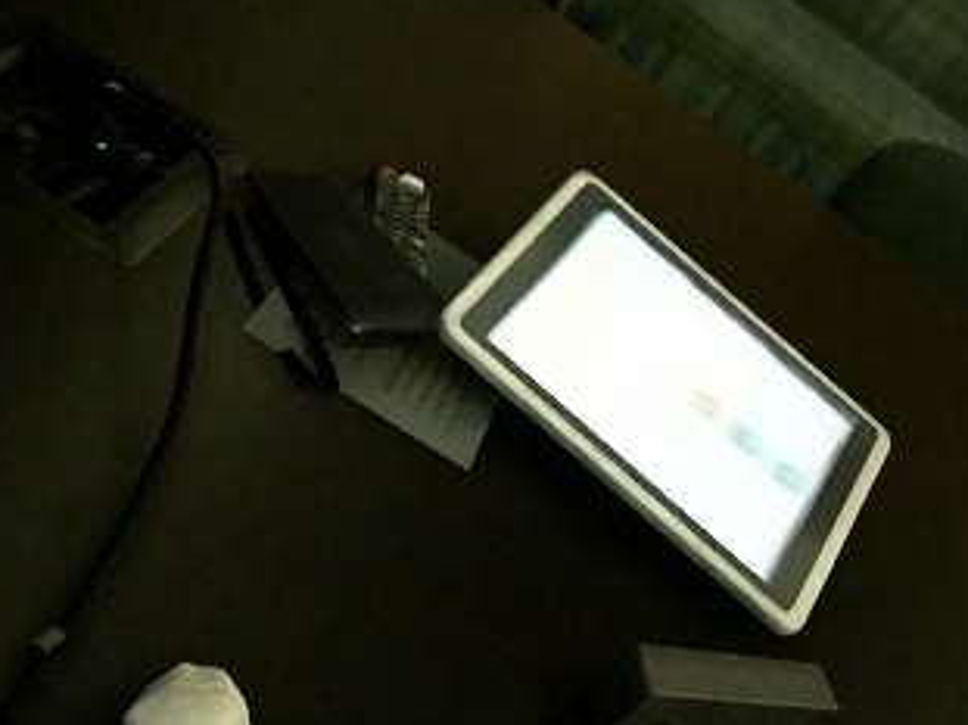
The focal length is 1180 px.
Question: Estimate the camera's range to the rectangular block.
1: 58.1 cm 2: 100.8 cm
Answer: 1

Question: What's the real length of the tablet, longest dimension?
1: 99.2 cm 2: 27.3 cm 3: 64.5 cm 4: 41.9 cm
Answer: 2

